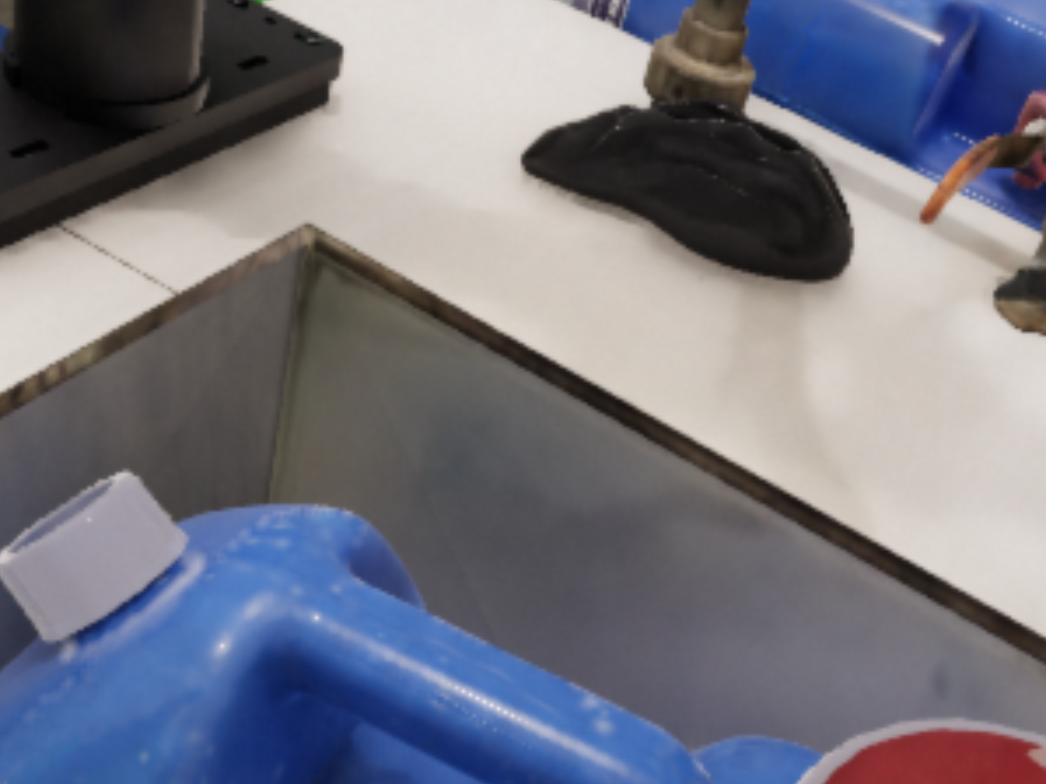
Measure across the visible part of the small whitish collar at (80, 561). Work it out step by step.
Actual size ≈ 4.0 cm
Edge pixels: (21, 604), (160, 505)
Apparent size = √((160 − 21)² + (604 − 505)²) = 171 px
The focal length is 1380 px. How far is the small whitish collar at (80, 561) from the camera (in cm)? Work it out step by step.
Depth = focal length × actual size ÷ apparent size = 1380 × 4.0 ÷ 171 = 32.3 cm
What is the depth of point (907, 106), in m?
0.648
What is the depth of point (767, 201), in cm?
53.1
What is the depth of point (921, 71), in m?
0.640
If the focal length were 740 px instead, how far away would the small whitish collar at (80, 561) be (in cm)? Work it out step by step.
Depth = focal length × actual size ÷ apparent size = 740 × 4.0 ÷ 171 = 17.3 cm
